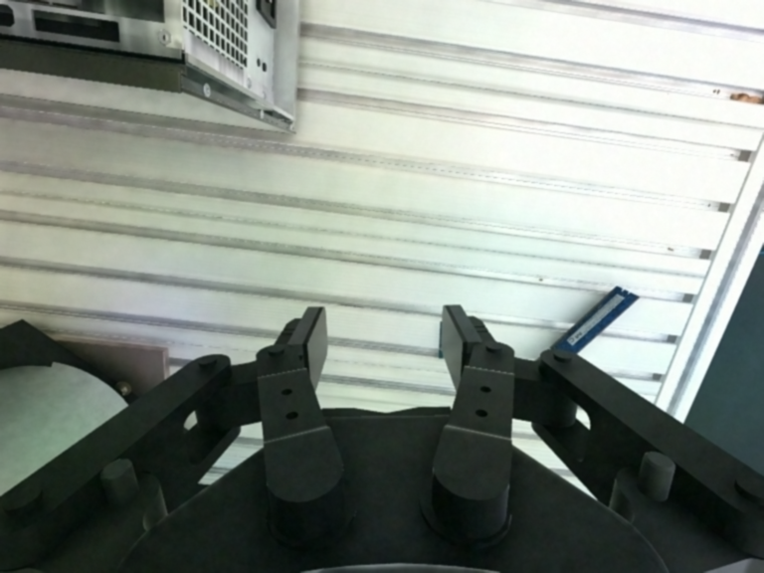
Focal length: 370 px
Input: Horizontal alignment with the blue memory module seen at (579, 335) requires moving which way, left or right?
Options: left | right
Output: right
Input: Where is the spot at pixel (460, 108) left-right relative to the gripper fingers, and how far?
Options: left: 5.8 centimeters | right: 5.8 centimeters
Output: right: 5.8 centimeters
Input: fingertips to the spot at pixel (715, 32), full move in tool frame pls
Options: left: 24.7 centimeters / up: 15.9 centimeters / forward: 18.0 centimeters | right: 24.7 centimeters / down: 15.9 centimeters / forward: 18.0 centimeters | right: 24.7 centimeters / up: 15.9 centimeters / forward: 18.0 centimeters | left: 24.7 centimeters / down: 15.9 centimeters / forward: 18.0 centimeters
Output: right: 24.7 centimeters / up: 15.9 centimeters / forward: 18.0 centimeters
Input: How much farther forward along the gripper's pointing direction is the blue memory module seen at (579, 335) than the fingertips?
Options: 6.2 centimeters | 9.6 centimeters | 22.8 centimeters | 14.8 centimeters
Output: 14.8 centimeters
Input: Under 9 centimeters from my fingertips to the spot at pixel (287, 271)?
Options: Yes | No
Output: No
Input: Would the jaws have to travel up or down in the wrist-cam image to be aimed directly at the blue memory module seen at (579, 335)?
Options: up | down
Output: down
